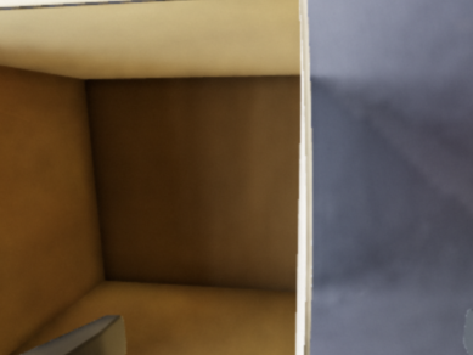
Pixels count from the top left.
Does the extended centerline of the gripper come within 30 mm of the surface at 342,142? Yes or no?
no
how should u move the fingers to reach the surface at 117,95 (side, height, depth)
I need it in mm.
left 95 mm, up 67 mm and forward 171 mm
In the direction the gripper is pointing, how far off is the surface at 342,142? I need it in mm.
154 mm
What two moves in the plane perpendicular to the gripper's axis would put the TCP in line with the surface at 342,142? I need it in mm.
right 43 mm and up 39 mm
